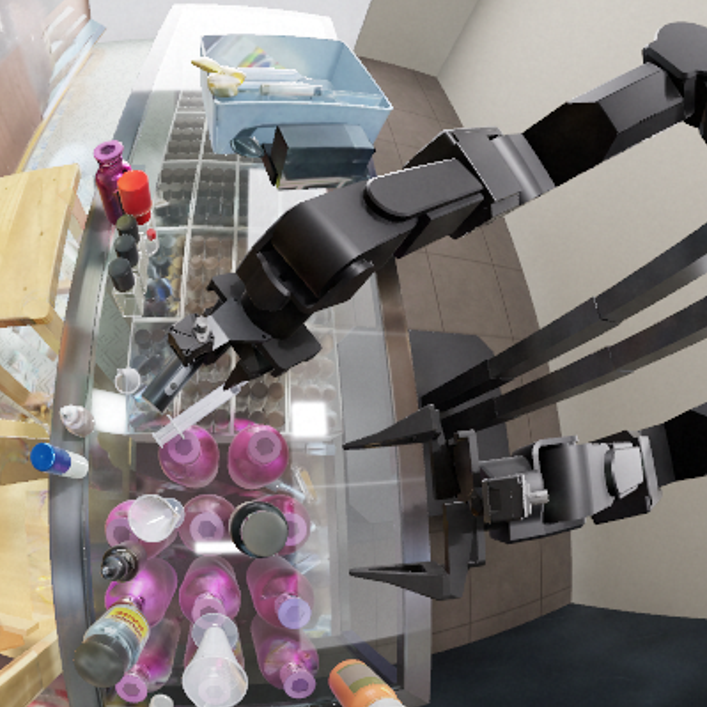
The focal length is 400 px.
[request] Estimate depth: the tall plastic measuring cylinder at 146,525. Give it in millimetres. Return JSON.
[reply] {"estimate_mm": 267}
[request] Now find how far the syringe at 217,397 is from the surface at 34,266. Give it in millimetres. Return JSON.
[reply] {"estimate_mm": 363}
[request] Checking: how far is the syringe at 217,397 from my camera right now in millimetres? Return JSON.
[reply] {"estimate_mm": 387}
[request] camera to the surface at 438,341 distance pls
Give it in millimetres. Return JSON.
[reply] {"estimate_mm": 1349}
